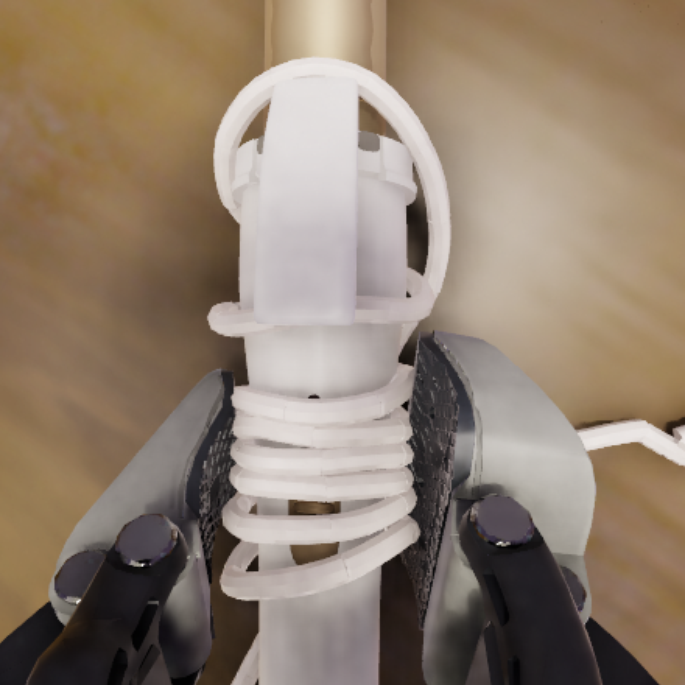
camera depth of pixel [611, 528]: 14.3 centimetres
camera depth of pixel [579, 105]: 13.7 centimetres
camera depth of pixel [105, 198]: 14.5 centimetres
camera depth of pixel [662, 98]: 13.6 centimetres
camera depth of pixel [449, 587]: 8.5 centimetres
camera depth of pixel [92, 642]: 6.3 centimetres
